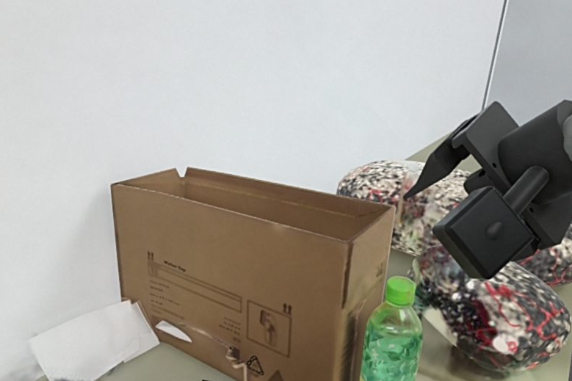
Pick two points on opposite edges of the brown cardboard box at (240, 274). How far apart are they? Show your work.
Real span ≈ 27.8 cm
Endpoints: (221, 372), (259, 179)
Span in pixels = √((259 - 221)² + (372 - 179)²) = 197 px
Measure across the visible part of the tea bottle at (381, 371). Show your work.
Real span ≈ 6.0 cm
Endpoints: (361, 368), (415, 378)
Span in pixels = √((415 - 361)² + (378 - 368)²) = 55 px
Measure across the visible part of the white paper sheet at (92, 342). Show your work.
Real span ≈ 8.5 cm
Endpoints: (77, 317), (109, 369)
Span in pixels = √((109 - 77)² + (369 - 317)²) = 61 px
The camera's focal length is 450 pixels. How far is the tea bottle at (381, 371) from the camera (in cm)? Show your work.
Distance = focal length · real span / span in pixels = 450 · 6.0 / 55 = 49.1 cm
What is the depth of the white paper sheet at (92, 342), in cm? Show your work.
Distance = focal length · real span / span in pixels = 450 · 8.5 / 61 = 62.7 cm
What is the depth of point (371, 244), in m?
0.51
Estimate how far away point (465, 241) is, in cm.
25.9
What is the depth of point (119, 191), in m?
0.61
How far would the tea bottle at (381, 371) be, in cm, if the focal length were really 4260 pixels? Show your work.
Distance = focal length · real span / span in pixels = 4260 · 6.0 / 55 = 464.7 cm
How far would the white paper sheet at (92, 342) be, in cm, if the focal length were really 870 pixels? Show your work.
Distance = focal length · real span / span in pixels = 870 · 8.5 / 61 = 121.2 cm
